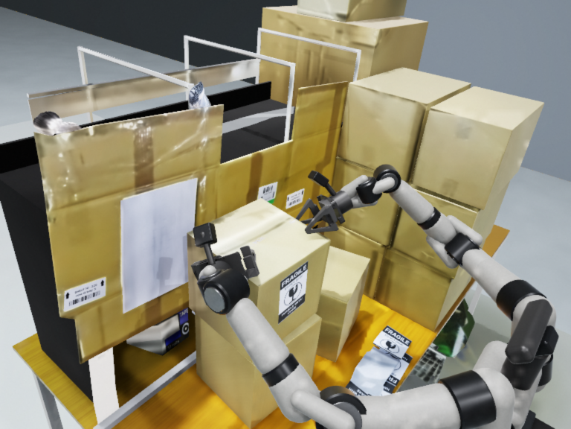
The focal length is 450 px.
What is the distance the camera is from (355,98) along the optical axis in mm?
1474

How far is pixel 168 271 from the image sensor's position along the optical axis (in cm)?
111.7

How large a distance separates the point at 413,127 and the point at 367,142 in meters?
0.170

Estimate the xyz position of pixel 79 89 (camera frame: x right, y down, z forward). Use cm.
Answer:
(-56.6, -34.4, 123.0)

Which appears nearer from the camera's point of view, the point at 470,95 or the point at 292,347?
the point at 292,347

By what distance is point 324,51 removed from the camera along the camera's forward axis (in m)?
1.665

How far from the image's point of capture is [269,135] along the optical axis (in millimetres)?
1468

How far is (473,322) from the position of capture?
8.160ft

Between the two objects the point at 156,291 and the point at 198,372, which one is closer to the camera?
the point at 156,291

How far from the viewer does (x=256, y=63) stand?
5.777 feet

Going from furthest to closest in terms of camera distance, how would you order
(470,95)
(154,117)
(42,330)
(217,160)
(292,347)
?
(470,95) → (42,330) → (292,347) → (217,160) → (154,117)

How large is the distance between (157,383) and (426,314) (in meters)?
0.936

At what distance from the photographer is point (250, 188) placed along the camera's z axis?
126.0cm

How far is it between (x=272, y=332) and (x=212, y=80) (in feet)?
3.672

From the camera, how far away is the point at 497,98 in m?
1.472

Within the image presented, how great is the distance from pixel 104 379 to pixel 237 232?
50.4 centimetres

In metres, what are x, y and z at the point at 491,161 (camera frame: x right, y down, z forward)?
(0.581, -0.148, 1.267)
